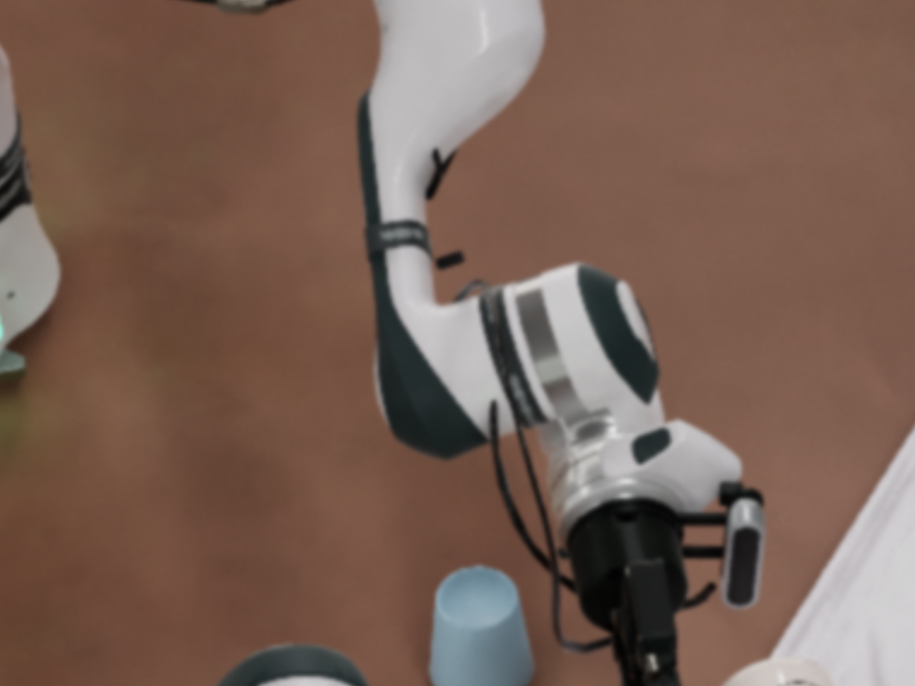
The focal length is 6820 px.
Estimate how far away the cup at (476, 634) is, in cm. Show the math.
Physical size ≈ 6.8 cm
Opposite edges: (433, 631), (527, 639)
Apparent size = sqrt((527 - 433)^2 + (639 - 631)^2) = 94 px
Distance = focal length * physical size / apparent size = 6820 * 6.8 / 94 = 493.4 cm
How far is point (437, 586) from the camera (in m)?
4.96
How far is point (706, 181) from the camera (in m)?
5.19
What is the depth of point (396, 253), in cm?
460.8
